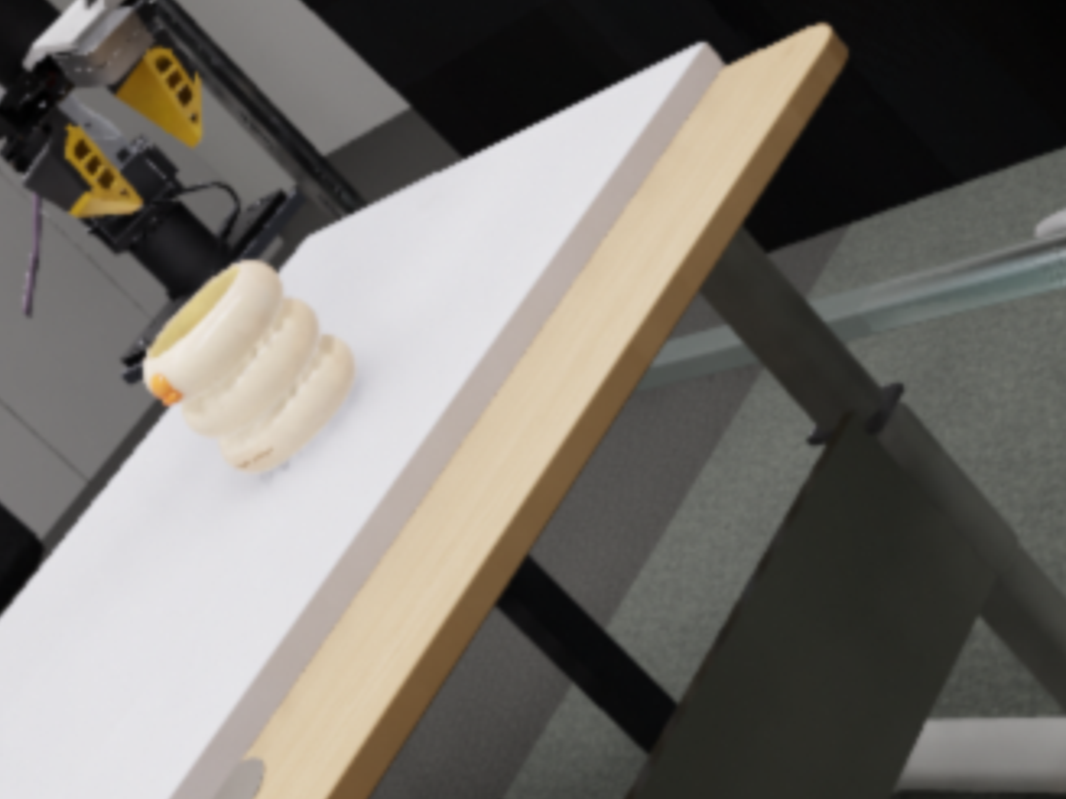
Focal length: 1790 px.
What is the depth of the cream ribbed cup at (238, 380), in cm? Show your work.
Physical span ≈ 10.2 cm
Endpoints: (191, 428), (311, 308)
Span in the image = √((311 − 191)² + (428 − 308)²) = 170 px
Depth = focal length × physical span / span in the image = 1790 × 10.2 / 170 = 107.4 cm
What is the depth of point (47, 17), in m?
1.048
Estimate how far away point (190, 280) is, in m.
1.516
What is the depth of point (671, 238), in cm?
94.2
